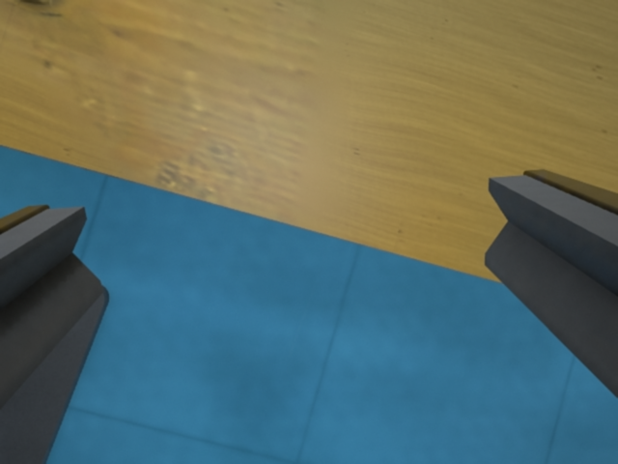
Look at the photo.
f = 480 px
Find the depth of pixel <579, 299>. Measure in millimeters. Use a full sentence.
The range from the camera to pixel <579, 299> is 73 mm.
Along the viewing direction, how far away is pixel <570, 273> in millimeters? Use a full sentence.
From the viewpoint of this photo, pixel <570, 273> is 77 mm away.
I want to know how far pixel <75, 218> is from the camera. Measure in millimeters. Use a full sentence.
The estimated depth of pixel <75, 218> from the camera is 93 mm.
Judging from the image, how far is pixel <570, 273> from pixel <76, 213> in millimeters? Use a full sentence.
A straight line from pixel <570, 273> to pixel <76, 213> would be 90 mm long.
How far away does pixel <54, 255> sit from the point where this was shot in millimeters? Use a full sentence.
Pixel <54, 255> sits 89 mm from the camera.
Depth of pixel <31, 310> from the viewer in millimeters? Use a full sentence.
The depth at pixel <31, 310> is 81 mm.
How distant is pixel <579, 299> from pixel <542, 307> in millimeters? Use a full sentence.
distance from pixel <542, 307> to pixel <579, 299> is roughly 7 mm
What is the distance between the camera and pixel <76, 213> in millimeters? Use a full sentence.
The distance between the lens and pixel <76, 213> is 94 mm.
